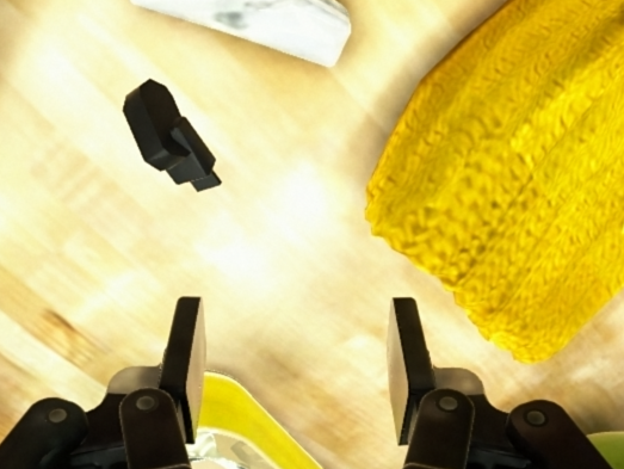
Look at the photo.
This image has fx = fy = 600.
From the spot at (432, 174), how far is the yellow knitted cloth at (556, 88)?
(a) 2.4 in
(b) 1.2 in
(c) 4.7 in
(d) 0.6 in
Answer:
a
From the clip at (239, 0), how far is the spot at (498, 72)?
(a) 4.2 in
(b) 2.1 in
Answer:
a
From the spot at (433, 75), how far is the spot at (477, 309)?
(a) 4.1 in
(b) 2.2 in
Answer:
a
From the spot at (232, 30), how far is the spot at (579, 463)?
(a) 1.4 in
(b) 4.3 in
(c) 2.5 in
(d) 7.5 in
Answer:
d
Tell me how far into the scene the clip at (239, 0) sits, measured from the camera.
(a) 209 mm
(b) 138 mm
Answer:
a
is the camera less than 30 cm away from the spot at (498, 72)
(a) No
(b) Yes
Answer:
b
